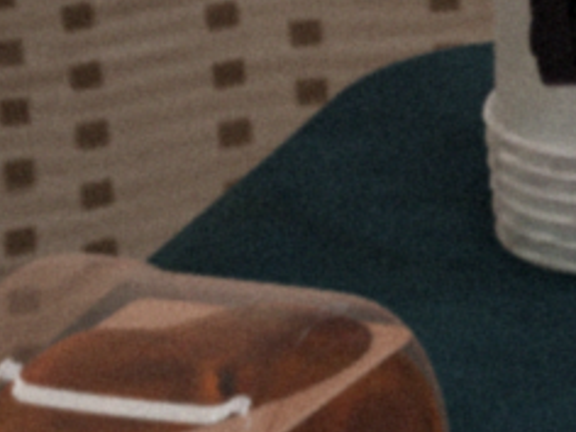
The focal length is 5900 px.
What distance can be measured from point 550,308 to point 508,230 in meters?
0.042

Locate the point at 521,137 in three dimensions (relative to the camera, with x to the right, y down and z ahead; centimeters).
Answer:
(4.9, -1.7, 125.2)

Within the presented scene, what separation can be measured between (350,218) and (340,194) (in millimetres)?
16

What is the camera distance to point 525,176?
1.258 m

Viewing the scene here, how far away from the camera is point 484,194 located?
1.307m

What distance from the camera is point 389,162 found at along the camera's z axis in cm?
133.3

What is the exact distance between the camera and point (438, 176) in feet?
4.332

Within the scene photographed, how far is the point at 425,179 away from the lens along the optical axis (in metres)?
1.320

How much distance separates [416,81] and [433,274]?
0.414 ft

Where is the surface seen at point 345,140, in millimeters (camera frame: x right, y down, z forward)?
(13, -17, 1350)

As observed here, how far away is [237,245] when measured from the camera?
1.294 meters

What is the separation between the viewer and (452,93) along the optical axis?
137.2cm

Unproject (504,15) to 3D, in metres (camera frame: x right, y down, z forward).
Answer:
(0.046, -0.043, 1.253)

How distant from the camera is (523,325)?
4.037ft

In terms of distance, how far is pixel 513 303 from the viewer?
4.078 ft
